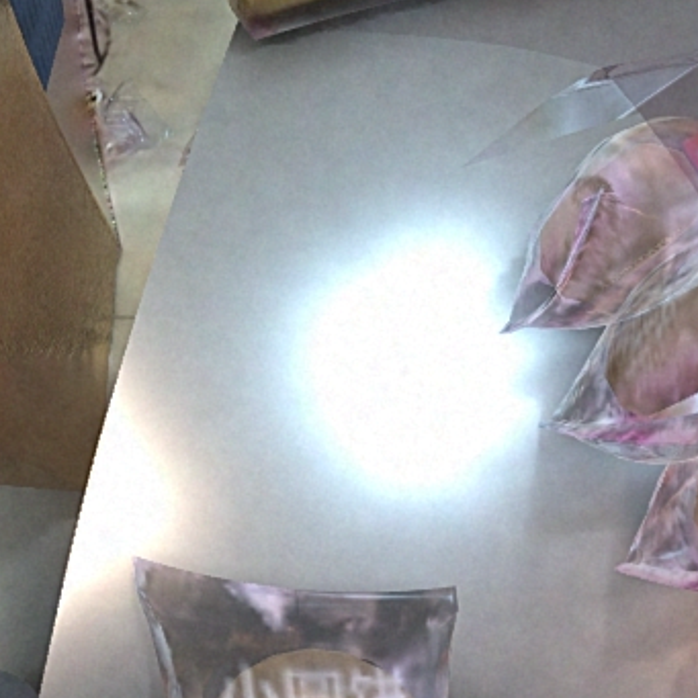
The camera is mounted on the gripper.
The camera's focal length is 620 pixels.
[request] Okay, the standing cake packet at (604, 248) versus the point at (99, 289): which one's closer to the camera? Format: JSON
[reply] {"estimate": "standing cake packet at (604, 248)"}
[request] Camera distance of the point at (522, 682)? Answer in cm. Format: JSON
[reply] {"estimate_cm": 14.6}
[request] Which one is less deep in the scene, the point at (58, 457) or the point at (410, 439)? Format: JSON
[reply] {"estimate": "point at (410, 439)"}
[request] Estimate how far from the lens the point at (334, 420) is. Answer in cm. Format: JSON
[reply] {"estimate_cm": 16.3}
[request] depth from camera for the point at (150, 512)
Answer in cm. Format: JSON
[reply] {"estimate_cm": 14.8}
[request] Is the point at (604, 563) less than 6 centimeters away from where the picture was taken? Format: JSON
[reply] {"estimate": false}
